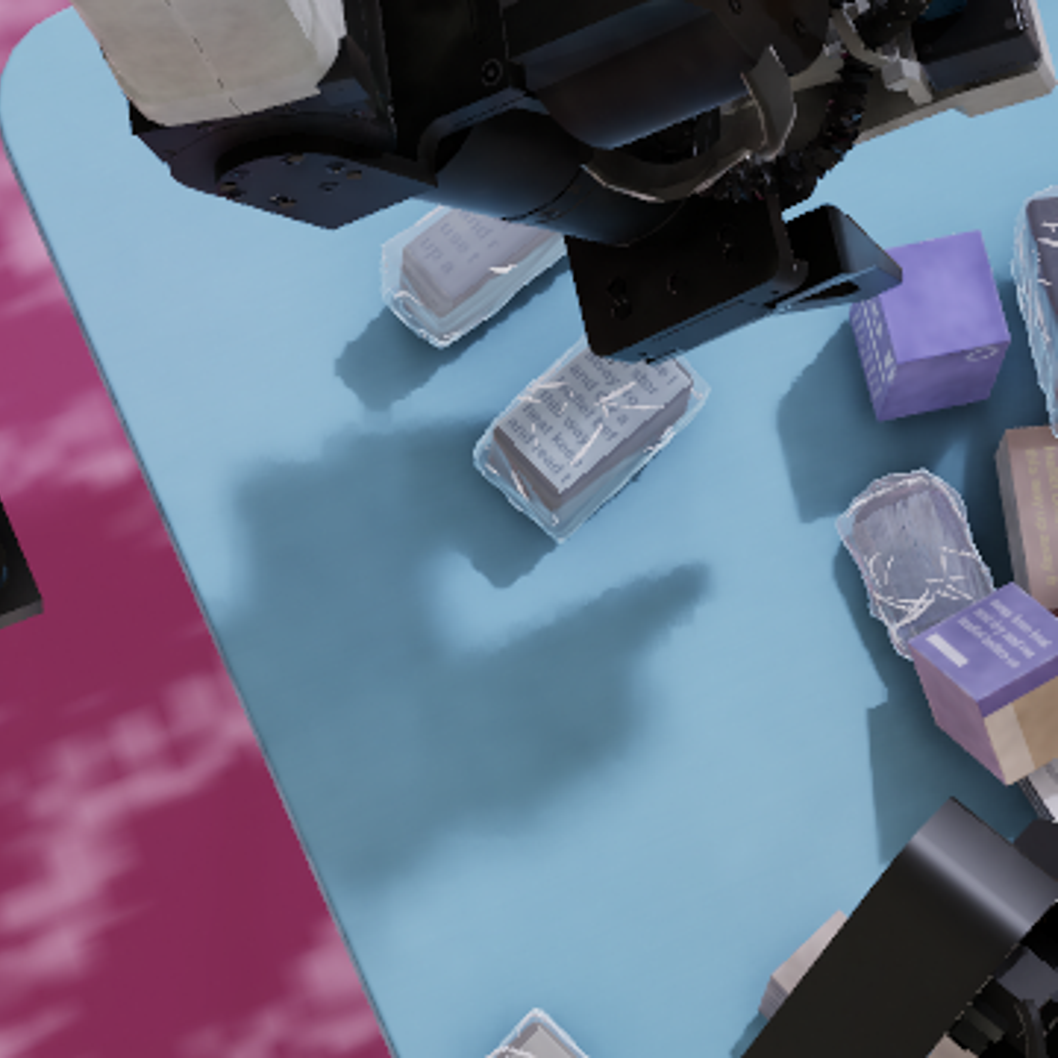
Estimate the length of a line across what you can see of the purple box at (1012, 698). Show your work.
Physical size ≈ 5.2 cm
Edge pixels: (961, 608), (1049, 762)
Size in pixels = √((1049 − 961)² + (762 − 608)²) = 177 px
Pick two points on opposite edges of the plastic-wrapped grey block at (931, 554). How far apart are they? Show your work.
Physical size ≈ 3.3 cm
Edge pixels: (864, 582), (972, 538)
Size in pixels = √((972 − 864)² + (582 − 538)²) = 117 px
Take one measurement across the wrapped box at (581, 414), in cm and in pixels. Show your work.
Physical size ≈ 4.0 cm
Edge pixels: (543, 373), (637, 473)
Size in pixels = √((637 − 543)² + (473 − 373)²) = 137 px
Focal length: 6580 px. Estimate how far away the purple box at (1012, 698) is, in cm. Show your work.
Depth = focal length × physical size / size in pixels = 6580 × 5.2 / 177 = 193.3 cm
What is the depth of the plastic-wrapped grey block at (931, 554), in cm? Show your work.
Depth = focal length × physical size / size in pixels = 6580 × 3.3 / 117 = 185.6 cm
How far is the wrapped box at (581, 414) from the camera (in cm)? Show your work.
Depth = focal length × physical size / size in pixels = 6580 × 4.0 / 137 = 192.1 cm
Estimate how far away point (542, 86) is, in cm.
164.0
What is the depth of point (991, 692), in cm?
182.0
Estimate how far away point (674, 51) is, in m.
1.618
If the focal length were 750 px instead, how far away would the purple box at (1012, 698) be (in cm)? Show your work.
Depth = focal length × physical size / size in pixels = 750 × 5.2 / 177 = 22.0 cm
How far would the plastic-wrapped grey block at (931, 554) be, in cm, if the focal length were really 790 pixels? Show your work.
Depth = focal length × physical size / size in pixels = 790 × 3.3 / 117 = 22.3 cm
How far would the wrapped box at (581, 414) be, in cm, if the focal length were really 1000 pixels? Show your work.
Depth = focal length × physical size / size in pixels = 1000 × 4.0 / 137 = 29.2 cm
